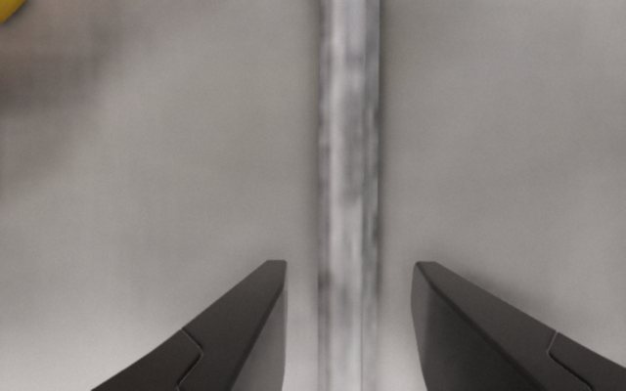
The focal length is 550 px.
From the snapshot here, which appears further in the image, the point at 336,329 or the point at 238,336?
the point at 336,329

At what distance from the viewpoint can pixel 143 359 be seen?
2.54 inches

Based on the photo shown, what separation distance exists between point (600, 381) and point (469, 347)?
0.019 meters

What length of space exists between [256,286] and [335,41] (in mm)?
52

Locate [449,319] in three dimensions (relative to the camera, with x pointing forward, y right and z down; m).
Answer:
(0.084, 0.021, 0.019)

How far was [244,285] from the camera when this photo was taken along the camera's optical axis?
0.294 ft

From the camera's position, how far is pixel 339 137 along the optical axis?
0.111 m

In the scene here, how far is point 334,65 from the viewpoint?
11.1cm

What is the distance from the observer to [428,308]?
3.66 inches

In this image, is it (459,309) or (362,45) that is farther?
(362,45)

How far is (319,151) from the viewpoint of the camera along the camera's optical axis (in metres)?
0.115

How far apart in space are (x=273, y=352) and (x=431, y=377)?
2.8 cm

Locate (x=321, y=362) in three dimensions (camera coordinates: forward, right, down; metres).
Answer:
(0.117, 0.002, 0.036)

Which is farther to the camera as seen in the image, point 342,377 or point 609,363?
point 342,377

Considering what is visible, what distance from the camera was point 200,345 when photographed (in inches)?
2.70

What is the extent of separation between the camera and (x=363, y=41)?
111mm
